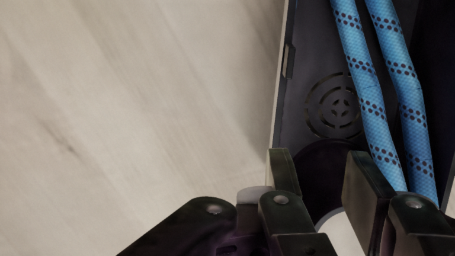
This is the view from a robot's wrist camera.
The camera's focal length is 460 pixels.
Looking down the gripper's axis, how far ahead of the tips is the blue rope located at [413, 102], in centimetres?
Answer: 7.9
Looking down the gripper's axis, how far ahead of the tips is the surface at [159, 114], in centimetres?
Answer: 11.4
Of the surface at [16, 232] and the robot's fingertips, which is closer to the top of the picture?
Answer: the robot's fingertips
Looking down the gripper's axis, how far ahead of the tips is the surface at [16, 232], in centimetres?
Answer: 11.1
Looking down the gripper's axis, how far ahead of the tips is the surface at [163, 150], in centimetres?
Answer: 11.4
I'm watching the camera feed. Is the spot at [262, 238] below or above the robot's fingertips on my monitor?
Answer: below
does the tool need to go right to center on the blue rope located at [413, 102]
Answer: yep
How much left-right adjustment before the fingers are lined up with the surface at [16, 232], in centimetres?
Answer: left 17.5
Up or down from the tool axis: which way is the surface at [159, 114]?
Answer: down
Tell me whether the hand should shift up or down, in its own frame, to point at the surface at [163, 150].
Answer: down
